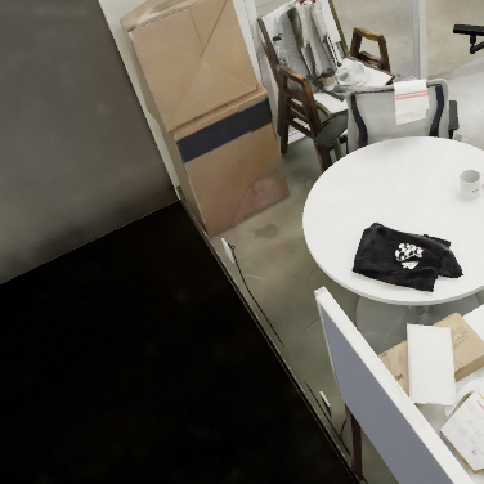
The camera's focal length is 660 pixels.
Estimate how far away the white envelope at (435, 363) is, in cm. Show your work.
True span ≈ 14.2 cm
Endpoints: (408, 365), (452, 363)
Apparent span = √((452 - 408)² + (365 - 363)²) = 44 px
Depth = focal length · true span / apparent span = 660 · 14.2 / 44 = 213.0 cm
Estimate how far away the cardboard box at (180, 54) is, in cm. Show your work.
True span ≈ 53.3 cm
Endpoints: (136, 74), (240, 28)
Apparent span = √((240 - 136)² + (74 - 28)²) = 114 px
Depth = focal length · true span / apparent span = 660 · 53.3 / 114 = 308.6 cm
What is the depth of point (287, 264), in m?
3.557
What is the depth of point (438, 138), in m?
2.954
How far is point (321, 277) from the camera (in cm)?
346.4
